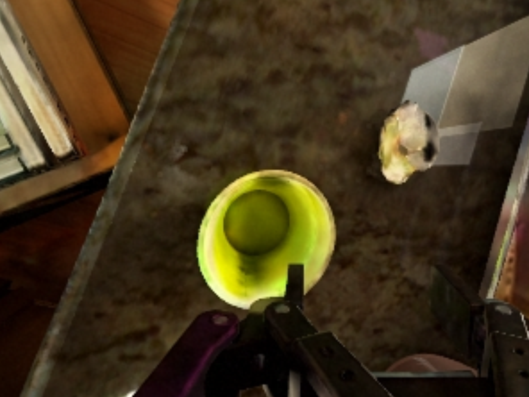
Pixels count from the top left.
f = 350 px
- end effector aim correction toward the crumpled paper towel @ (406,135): Right 6 centimetres and up 6 centimetres
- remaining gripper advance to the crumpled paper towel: 12 centimetres
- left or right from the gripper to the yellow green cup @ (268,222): Left
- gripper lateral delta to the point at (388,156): Right 5 centimetres
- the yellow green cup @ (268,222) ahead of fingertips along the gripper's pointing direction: 12 centimetres
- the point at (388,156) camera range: 30 centimetres
